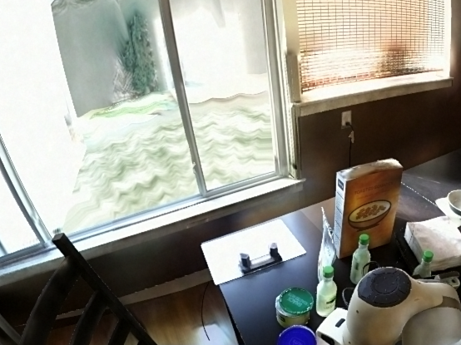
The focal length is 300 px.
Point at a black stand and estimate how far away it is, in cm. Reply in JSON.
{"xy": [275, 235], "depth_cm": 102.8}
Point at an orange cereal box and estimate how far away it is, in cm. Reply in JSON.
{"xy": [369, 192], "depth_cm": 80.1}
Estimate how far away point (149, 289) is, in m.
1.659
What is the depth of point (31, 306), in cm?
134.8
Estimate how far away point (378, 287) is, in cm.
35.3
